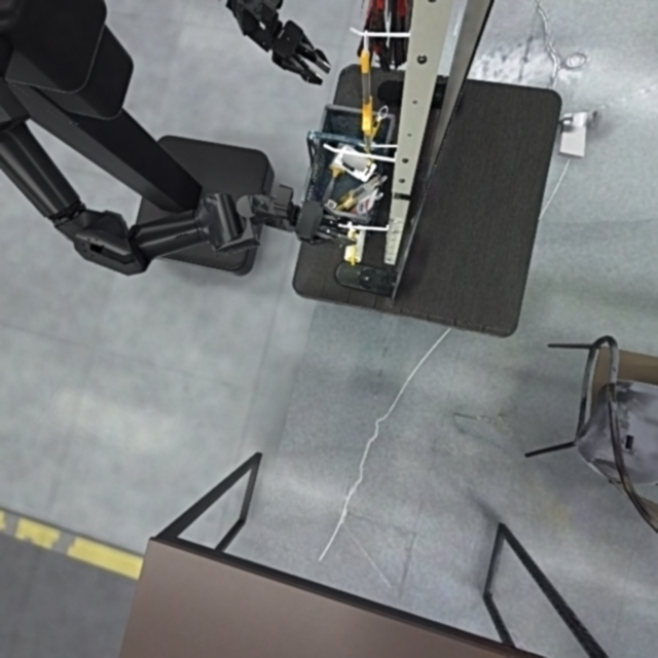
**How far does the camera sit from the paint brush near [365, 76] in millimeters?**
612

**Is the point at [465, 249] nearer the camera than the point at [388, 627] is? Write 1 for yes and 0 for no.**
0

**What is the distance between the camera and the point at [512, 152] in millimeters?**
1173

